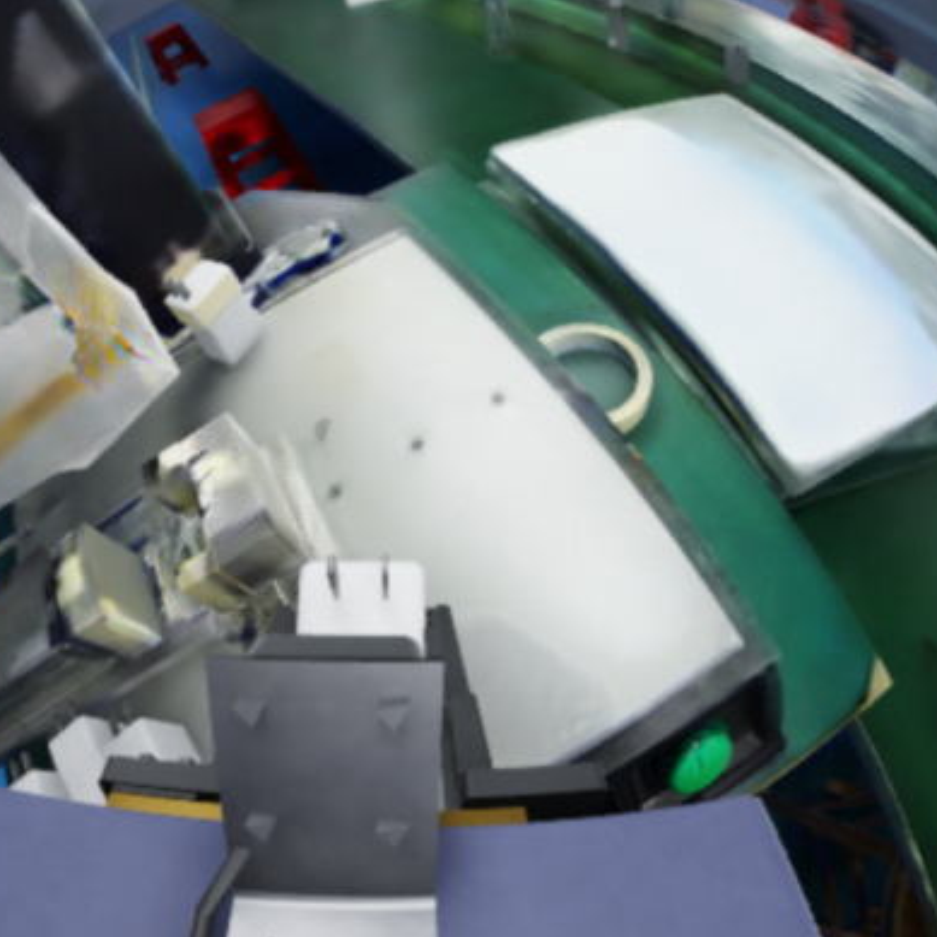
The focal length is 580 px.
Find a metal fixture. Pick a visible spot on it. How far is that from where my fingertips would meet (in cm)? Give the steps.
Where the fingertips would meet: at (363, 630), depth ≈ 15.8 cm
Metal fixture: at (242, 492), depth ≈ 27.1 cm
Ahead = object depth − fingertip depth = 27.1 − 15.8 = 11.3 cm
Right of the fingertips ≈ -6.4 cm
Down from the fingertips ≈ -5.1 cm
Straight-line distance = √(ahead² + right² + down²) = √(11.3² + (-6.4)² + (-5.1)²) = 14.0 cm
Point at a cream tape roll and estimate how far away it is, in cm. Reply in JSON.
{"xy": [557, 345], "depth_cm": 41.6}
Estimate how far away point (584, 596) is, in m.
0.268
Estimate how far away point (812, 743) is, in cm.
28.3
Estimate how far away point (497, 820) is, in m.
0.087
